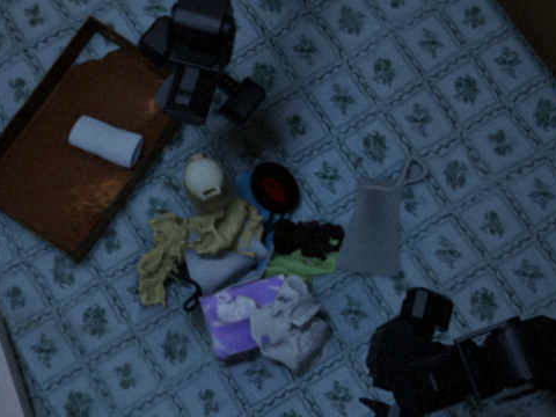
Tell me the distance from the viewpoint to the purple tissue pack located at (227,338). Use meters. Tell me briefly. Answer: 1.61 metres from the camera.
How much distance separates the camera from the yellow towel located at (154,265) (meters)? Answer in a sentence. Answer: The yellow towel located at (154,265) sits about 1.66 metres away.
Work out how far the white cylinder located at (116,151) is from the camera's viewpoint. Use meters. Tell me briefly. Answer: 1.71 metres.
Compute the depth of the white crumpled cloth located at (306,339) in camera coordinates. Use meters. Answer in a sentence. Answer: I'd say 1.60 metres.
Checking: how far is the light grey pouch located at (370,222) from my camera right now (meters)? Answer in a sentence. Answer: It's 1.68 metres away.
